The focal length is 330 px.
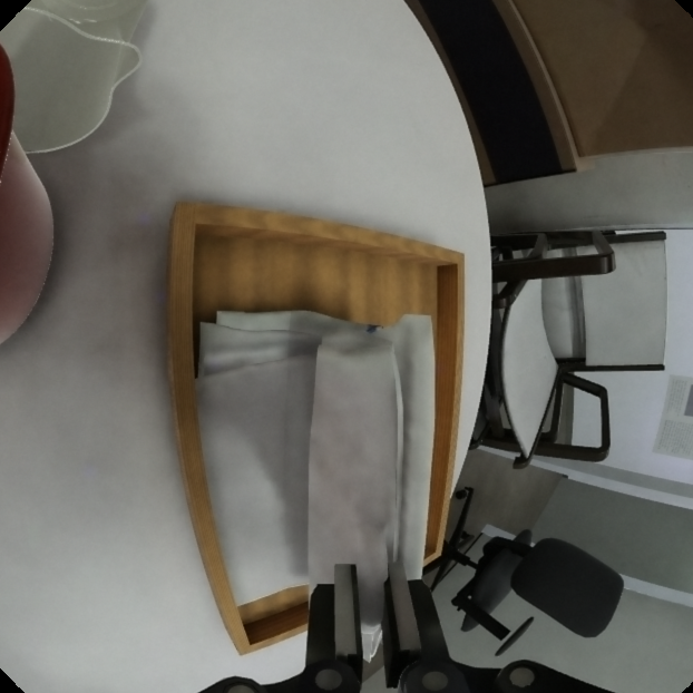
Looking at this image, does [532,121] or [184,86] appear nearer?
[184,86]

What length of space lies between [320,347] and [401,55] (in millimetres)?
253

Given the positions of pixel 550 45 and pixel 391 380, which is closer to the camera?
pixel 391 380

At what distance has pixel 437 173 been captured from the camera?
8.50 inches

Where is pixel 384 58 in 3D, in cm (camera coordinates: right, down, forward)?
(2.8, -21.7, 17.9)

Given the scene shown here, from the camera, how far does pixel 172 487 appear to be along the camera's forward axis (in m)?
0.127

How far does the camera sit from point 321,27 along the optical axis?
0.478 ft

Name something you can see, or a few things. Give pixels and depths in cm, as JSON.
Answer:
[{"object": "wooden tray wall", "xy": [214, 563], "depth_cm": 11.5}, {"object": "office chair", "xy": [543, 579], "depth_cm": 86.3}]

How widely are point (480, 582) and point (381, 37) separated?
1538 mm

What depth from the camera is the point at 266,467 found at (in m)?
0.141

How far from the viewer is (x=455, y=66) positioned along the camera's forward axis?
1.631 feet

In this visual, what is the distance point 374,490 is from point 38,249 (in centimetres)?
13.4

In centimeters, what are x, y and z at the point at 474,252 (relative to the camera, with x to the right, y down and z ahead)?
(10.5, -7.8, 24.8)

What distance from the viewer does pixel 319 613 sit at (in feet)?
0.213

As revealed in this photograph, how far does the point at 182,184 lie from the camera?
0.120 m

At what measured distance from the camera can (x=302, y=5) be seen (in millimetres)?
134

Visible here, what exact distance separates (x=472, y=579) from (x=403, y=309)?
4.800 ft
